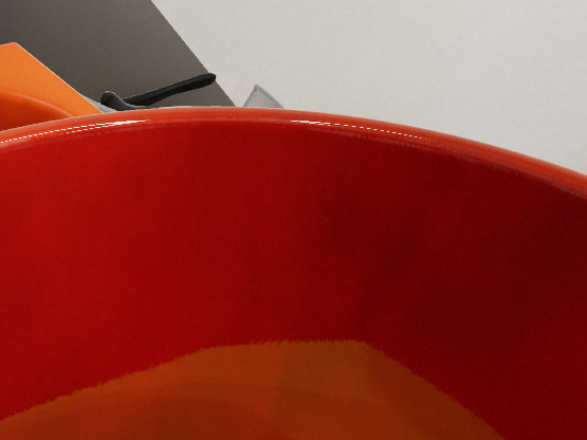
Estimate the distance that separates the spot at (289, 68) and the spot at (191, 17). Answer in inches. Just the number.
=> 8.5
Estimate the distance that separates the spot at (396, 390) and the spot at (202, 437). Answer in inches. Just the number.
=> 1.1
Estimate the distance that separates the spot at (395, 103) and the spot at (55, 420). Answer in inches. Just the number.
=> 51.4
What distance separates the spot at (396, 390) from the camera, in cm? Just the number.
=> 7.8
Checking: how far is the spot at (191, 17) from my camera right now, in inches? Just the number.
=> 41.6
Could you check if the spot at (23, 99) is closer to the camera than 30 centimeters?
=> Yes
